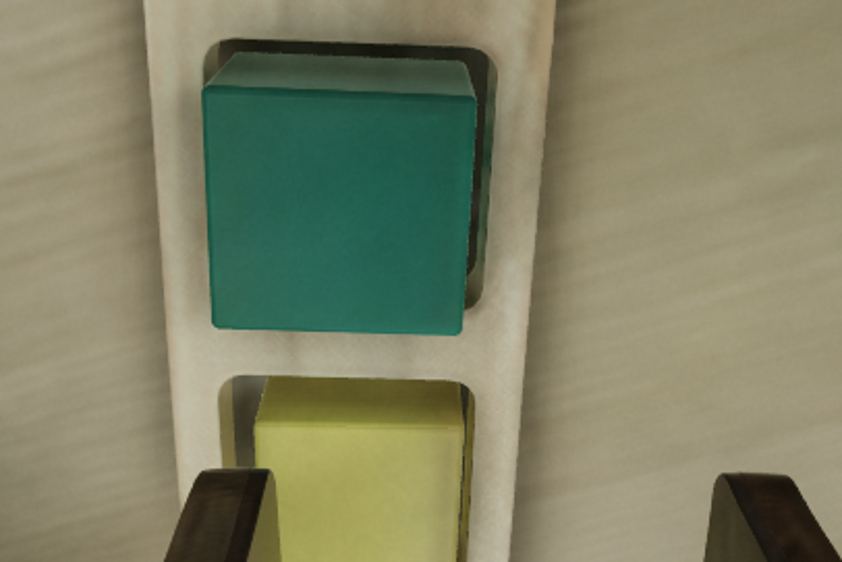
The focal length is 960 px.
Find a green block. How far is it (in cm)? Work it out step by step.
Pixel: (303, 249)
Edge pixels: (332, 331), (340, 56)
Size in the image = √((340 - 332)² + (331 - 56)²) = 275 px
True size ≈ 3.8 cm
Distance from the camera = focal length · true size / size in the image = 960 · 3.8 / 275 = 13.3 cm
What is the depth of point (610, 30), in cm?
14.2
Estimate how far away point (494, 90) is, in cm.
13.2
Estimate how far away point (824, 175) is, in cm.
15.1
